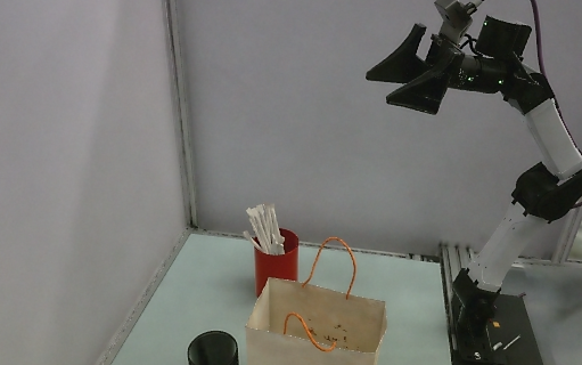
- What's the distance between the beige paper takeout bag at (x=281, y=361) and the spot at (x=534, y=226)?
A: 272.9cm
B: 55.1cm
C: 94.0cm
D: 160.1cm
- B
- Tell me if the spot at (x=534, y=226) is beyond 40cm from the camera.
A: Yes
B: No
- A
- Using depth, how far is the spot at (x=509, y=65) from the spot at (x=120, y=338)?
A: 406.5cm
B: 199.1cm
C: 97.5cm
- C
- What's the distance from my viewpoint to the beige paper takeout bag at (x=281, y=361)?
A: 46.9cm
B: 80.8cm
- B
- How far does the camera sit from the spot at (x=120, y=338)?
A: 113.5cm
B: 249.4cm
C: 548.0cm
- A
- How far is the spot at (x=264, y=307) from the spot at (x=476, y=295)?
A: 93.3cm
B: 45.9cm
- B
- what depth is the spot at (x=501, y=262) at
A: 48.4cm
B: 101.2cm
- B
- I'm trying to tell which is farther from the camera, the spot at (x=170, y=1) or the spot at (x=509, y=65).
A: the spot at (x=509, y=65)
B: the spot at (x=170, y=1)
- B
